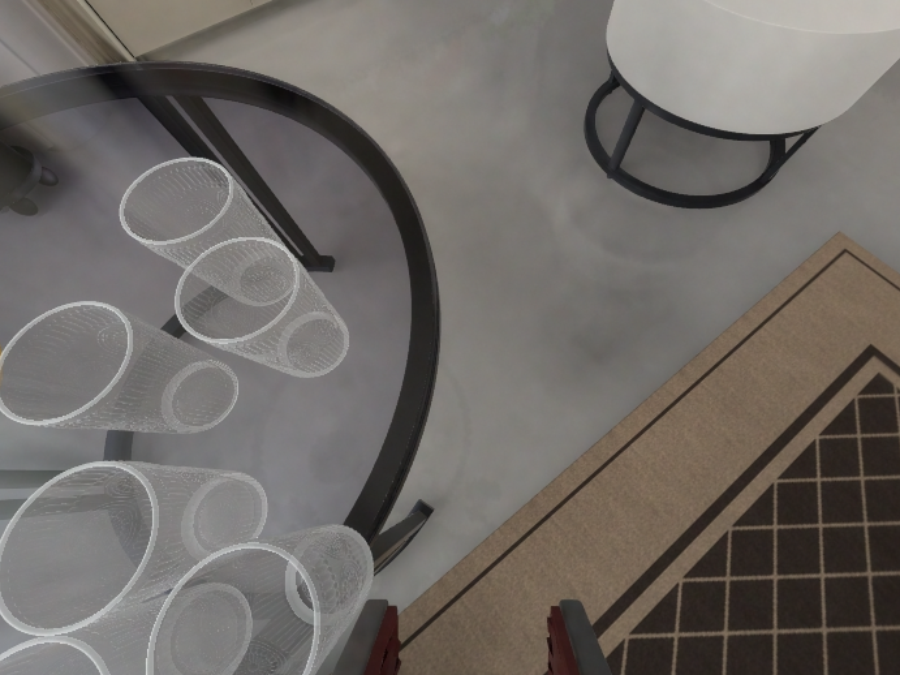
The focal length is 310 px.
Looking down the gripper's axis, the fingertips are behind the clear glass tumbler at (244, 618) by 10 cm.
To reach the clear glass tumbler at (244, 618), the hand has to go left.
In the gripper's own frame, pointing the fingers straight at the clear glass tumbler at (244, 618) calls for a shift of 14 cm left and 10 cm down.
